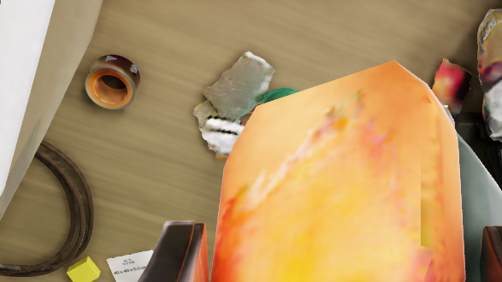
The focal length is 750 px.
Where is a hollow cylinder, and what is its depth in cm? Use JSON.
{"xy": [93, 81], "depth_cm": 63.1}
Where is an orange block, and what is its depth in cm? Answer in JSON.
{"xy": [315, 260], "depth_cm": 13.6}
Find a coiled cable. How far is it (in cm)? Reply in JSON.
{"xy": [60, 175], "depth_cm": 71.8}
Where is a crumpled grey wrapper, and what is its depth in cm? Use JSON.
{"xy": [241, 92], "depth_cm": 65.8}
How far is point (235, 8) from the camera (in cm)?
61.4
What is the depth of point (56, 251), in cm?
79.0
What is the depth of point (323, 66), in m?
0.648
